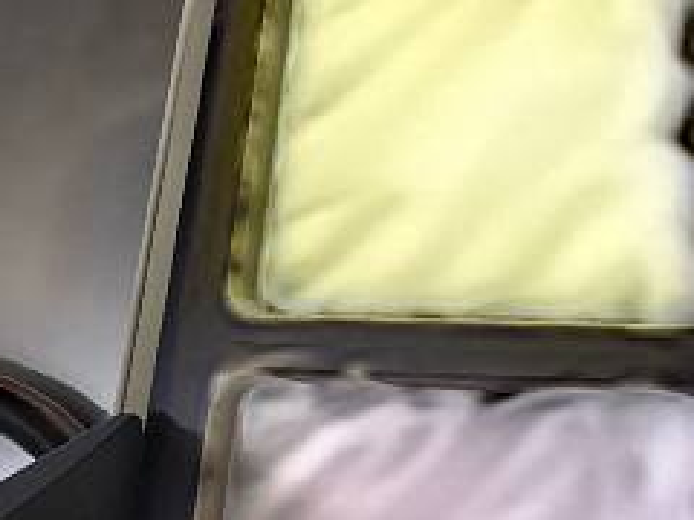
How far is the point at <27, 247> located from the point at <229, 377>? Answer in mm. 75
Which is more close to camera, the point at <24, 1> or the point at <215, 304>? point at <215, 304>
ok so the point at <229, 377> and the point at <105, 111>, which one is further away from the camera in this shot point at <105, 111>
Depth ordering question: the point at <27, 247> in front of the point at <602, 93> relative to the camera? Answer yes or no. No.
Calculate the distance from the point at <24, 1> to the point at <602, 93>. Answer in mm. 135
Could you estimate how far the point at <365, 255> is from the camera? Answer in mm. 125
